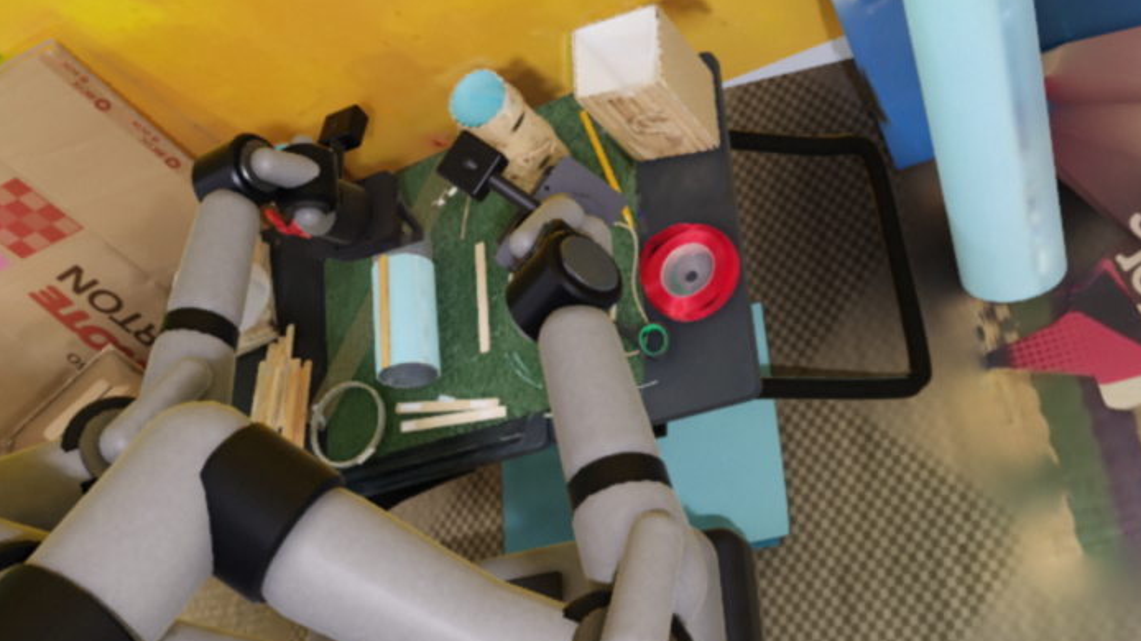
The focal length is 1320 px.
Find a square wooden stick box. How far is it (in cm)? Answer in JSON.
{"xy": [665, 76], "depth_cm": 120.5}
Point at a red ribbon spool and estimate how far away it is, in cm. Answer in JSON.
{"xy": [699, 272], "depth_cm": 126.6}
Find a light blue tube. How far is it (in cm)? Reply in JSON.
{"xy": [401, 293], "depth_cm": 138.2}
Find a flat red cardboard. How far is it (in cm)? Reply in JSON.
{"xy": [1110, 327], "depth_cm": 125.4}
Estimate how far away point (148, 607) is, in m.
0.690
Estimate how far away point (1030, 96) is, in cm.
114.7
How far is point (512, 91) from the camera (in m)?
1.305
